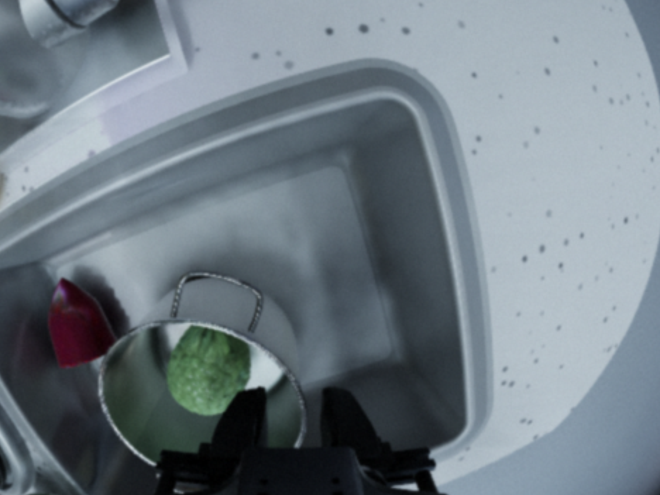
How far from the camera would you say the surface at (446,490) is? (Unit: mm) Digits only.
896
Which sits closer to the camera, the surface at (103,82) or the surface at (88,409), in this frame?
surface at (103,82)
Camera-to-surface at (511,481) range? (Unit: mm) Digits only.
947
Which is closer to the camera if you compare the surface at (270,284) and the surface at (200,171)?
surface at (200,171)
